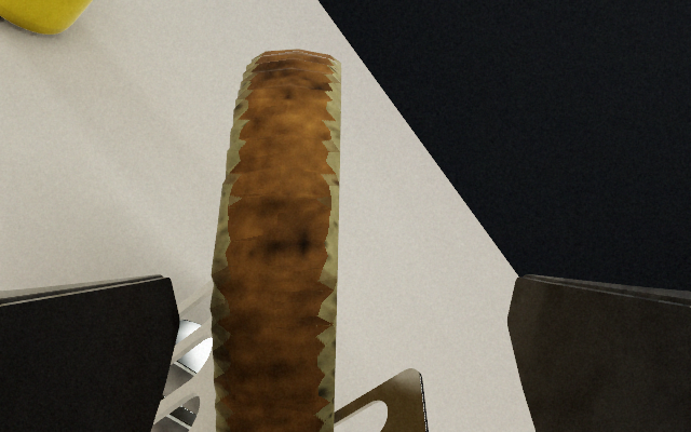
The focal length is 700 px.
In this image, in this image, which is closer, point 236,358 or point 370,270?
point 236,358

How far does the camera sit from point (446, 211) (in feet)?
1.712

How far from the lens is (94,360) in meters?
0.085

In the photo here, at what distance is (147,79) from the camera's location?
1.004 feet

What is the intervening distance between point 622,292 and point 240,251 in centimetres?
5.9

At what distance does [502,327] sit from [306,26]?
0.260 meters

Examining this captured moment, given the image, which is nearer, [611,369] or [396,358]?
[611,369]

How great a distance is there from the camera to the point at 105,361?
8.8cm

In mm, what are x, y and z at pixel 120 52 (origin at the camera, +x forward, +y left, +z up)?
(302, 98, 71)

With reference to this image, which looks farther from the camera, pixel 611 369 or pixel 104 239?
pixel 104 239

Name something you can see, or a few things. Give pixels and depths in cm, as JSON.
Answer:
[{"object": "bread slice", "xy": [273, 208], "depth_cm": 11.4}]

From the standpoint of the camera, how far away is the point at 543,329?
0.102m

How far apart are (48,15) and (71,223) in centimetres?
8.6

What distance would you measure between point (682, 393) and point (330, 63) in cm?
10.2

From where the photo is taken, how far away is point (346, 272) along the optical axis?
344 millimetres

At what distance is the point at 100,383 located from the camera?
8.7 centimetres

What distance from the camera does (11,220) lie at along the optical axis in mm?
204

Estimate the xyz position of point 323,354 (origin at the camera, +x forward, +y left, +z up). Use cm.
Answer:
(11.3, 0.4, -2.3)
